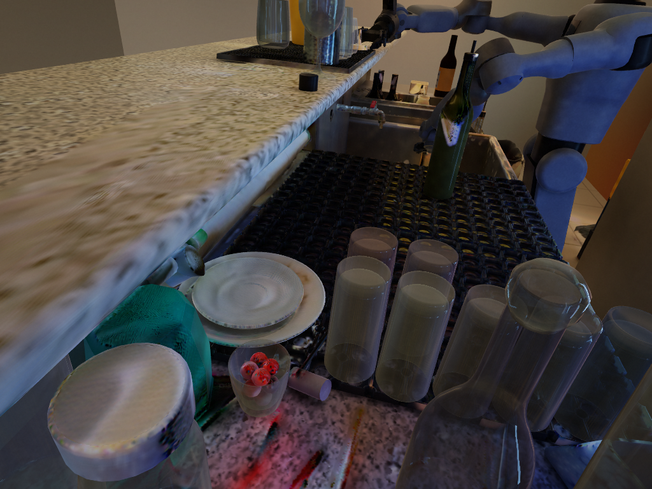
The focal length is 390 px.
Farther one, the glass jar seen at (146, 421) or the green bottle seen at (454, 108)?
the green bottle
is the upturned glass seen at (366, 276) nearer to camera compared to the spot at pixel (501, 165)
yes
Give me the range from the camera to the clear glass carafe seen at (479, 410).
~267 millimeters
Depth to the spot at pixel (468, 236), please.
~798 millimeters
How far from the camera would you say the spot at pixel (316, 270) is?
~647 millimeters
